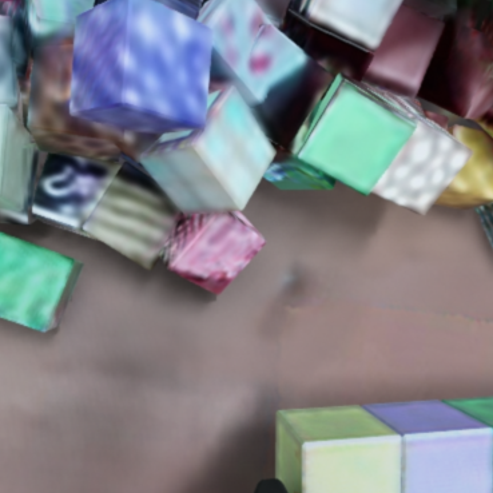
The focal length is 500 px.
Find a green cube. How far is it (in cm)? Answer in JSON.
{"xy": [34, 277], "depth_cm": 12.8}
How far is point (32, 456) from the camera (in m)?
0.145
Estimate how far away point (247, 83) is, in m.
0.109
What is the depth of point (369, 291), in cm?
16.6
